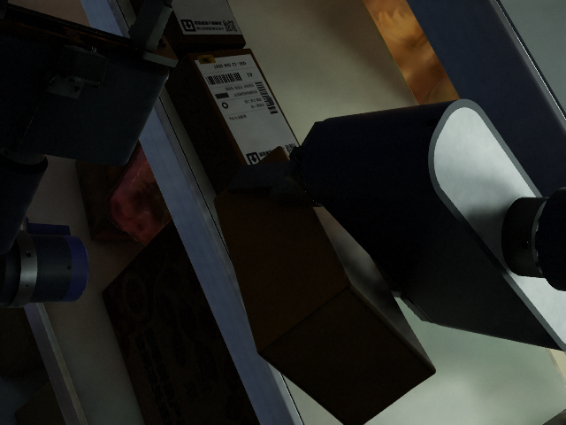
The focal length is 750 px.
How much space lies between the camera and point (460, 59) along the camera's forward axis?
0.485 meters

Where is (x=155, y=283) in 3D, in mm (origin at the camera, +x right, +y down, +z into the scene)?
(-176, 98, 1033)

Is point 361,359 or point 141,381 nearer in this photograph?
point 361,359

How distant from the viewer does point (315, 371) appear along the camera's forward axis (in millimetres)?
369

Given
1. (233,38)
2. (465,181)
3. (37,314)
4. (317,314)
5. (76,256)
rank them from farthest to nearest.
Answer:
(37,314) → (233,38) → (76,256) → (317,314) → (465,181)

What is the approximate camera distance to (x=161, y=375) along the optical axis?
1.054 meters

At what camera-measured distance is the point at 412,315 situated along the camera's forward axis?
828mm

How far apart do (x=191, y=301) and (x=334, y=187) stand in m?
0.640

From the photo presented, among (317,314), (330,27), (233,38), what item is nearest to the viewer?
(317,314)

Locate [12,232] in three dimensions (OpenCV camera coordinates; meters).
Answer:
(-0.209, 0.015, 0.581)

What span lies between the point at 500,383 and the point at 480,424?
6.6 centimetres

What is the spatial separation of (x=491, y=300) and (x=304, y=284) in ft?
0.305

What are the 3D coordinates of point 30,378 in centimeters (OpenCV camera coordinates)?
(-49.0, 32.2, 145.4)

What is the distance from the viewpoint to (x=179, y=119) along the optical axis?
774mm

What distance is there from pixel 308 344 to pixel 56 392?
84.0 cm

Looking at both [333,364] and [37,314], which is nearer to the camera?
[333,364]

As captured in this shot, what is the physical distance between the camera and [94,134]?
545 mm

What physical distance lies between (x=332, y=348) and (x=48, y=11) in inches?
46.31

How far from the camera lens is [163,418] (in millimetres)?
1065

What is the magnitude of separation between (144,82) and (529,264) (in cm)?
31.1

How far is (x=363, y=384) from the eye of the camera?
381mm

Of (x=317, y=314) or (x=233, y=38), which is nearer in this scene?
(x=317, y=314)

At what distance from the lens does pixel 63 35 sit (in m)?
0.492
